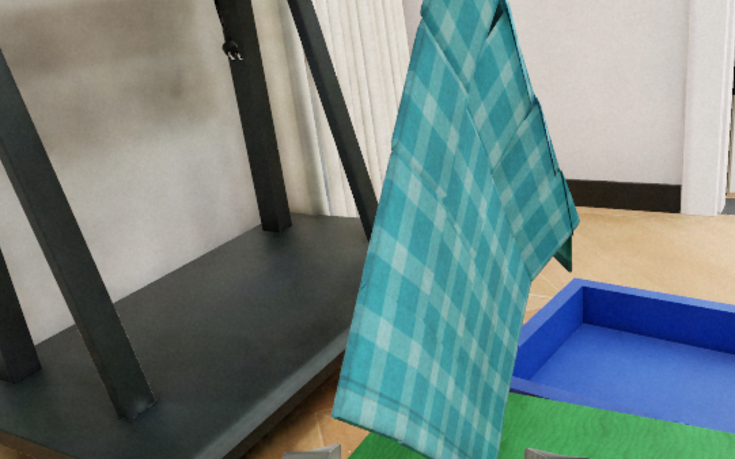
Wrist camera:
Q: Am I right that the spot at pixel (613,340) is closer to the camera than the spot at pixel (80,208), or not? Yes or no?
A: yes
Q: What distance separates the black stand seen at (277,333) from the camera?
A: Maybe 912 millimeters.
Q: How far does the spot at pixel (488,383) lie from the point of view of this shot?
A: Somewhere near 544 millimeters.
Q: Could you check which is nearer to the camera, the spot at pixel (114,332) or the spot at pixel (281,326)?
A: The spot at pixel (114,332), by the look of it.
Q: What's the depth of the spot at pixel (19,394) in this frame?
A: That's 854 millimeters.
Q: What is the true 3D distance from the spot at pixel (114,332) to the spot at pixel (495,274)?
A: It's about 444 millimeters.
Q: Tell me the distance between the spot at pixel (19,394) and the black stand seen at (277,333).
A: They're about 314 millimeters apart.
